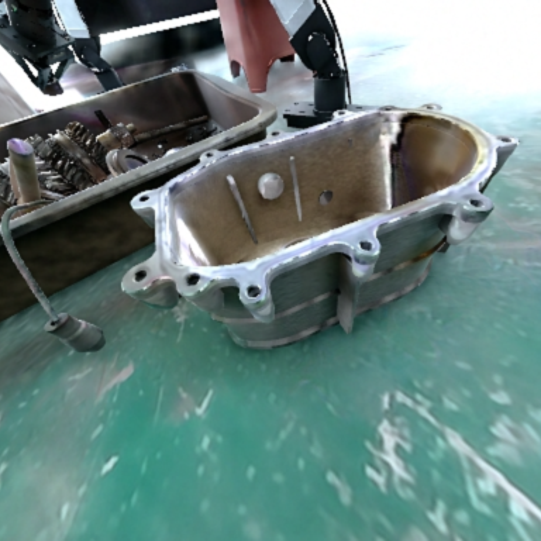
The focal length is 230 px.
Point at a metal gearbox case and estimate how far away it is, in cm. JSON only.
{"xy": [307, 199], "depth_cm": 26.0}
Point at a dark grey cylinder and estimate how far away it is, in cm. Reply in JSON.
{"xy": [76, 337], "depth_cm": 19.6}
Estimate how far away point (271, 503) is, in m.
0.159
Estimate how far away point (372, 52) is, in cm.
76.6
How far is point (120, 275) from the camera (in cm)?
30.7
